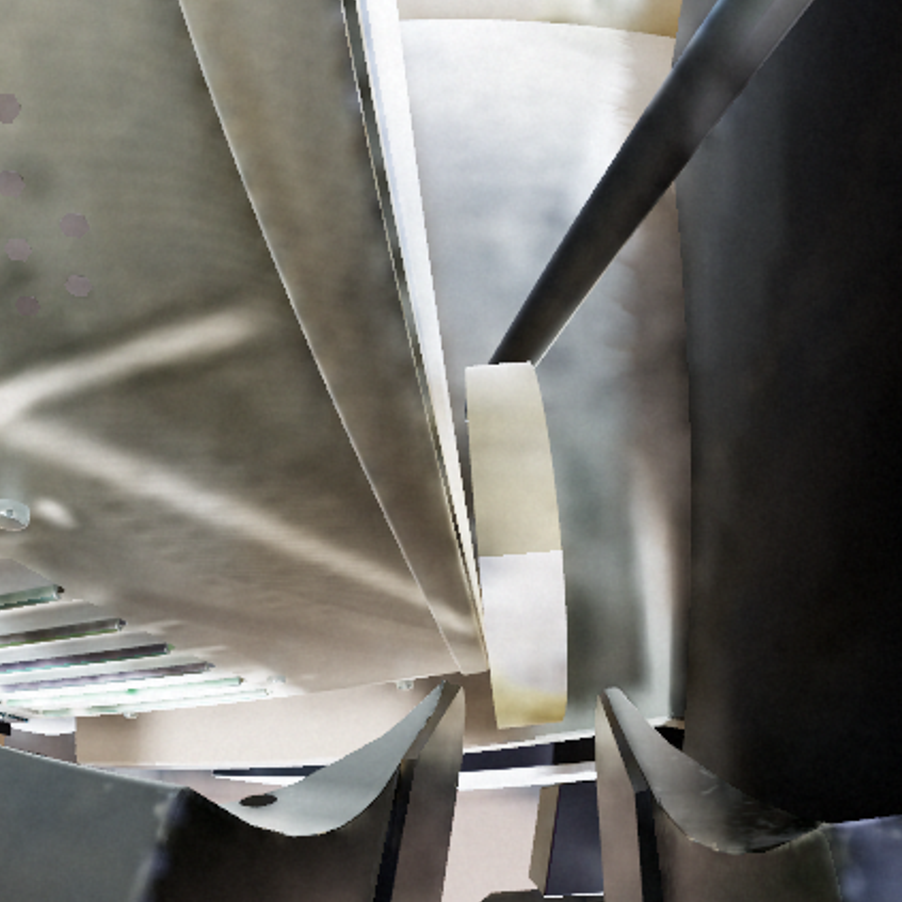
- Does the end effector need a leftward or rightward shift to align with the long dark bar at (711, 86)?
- right
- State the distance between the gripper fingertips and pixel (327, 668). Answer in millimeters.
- 53 mm
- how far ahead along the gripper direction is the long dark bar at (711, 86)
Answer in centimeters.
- 2.8 cm
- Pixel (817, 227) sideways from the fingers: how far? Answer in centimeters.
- 5.7 cm right
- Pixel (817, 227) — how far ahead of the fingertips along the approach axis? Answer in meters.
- 0.044 m
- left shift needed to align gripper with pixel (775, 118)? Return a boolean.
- false
